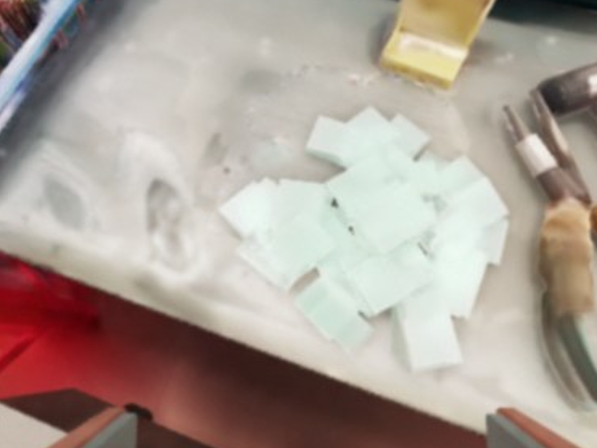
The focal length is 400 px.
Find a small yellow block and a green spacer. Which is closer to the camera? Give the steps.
Small yellow block: pixel (433, 33), depth ~ 25.2 cm
Green spacer: pixel (385, 224), depth ~ 20.0 cm
Depths: 20.0 < 25.2
Answer: green spacer
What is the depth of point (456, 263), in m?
0.206
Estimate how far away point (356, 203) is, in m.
0.208
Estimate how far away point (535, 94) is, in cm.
23.6
